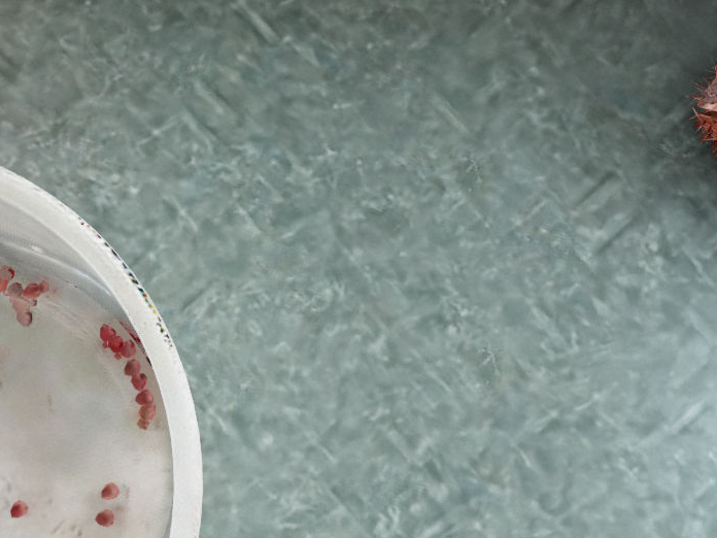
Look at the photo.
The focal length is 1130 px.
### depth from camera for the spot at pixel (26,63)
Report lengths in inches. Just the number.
13.1

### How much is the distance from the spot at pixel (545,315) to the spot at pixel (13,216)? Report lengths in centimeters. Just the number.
14.8

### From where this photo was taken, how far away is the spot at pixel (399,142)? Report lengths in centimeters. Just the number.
32.9

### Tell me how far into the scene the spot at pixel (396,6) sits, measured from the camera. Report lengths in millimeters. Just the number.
333

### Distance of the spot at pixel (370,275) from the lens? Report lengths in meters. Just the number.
0.324

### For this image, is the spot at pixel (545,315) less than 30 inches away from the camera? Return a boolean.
true

